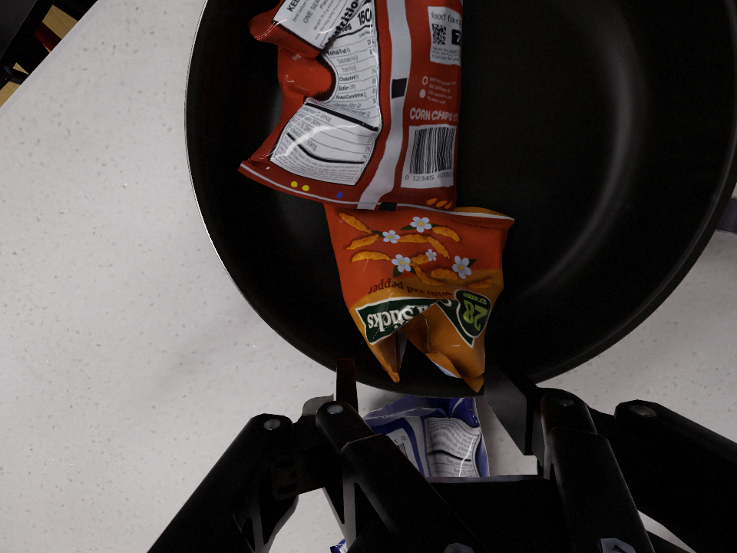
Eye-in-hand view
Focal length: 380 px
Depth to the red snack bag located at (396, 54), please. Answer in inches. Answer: about 7in
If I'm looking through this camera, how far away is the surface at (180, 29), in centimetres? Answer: about 22cm
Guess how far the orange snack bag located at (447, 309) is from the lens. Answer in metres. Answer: about 0.20m
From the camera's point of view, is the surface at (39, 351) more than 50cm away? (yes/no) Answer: no
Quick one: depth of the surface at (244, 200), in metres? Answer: about 0.23m
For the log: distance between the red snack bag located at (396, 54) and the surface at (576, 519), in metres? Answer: about 0.19m
